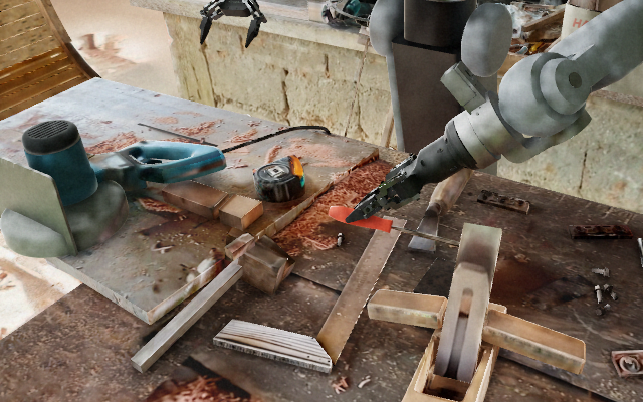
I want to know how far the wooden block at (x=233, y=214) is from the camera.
The camera depth at the wooden block at (x=233, y=214) is 103.9 centimetres.

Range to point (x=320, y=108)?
Point (x=320, y=108) sits 282.5 centimetres from the camera.

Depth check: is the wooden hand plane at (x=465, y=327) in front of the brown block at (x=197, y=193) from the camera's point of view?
yes

